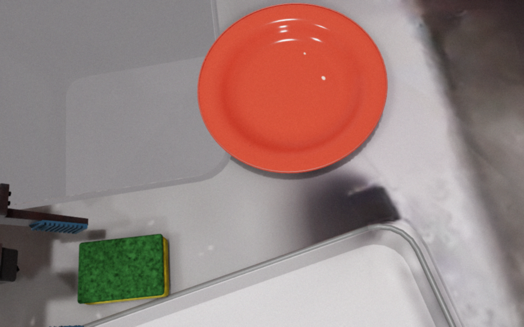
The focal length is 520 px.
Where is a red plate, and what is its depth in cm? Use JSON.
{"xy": [305, 117], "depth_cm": 52.4}
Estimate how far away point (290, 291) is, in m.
0.507
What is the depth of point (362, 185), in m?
0.502
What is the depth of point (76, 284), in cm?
50.0
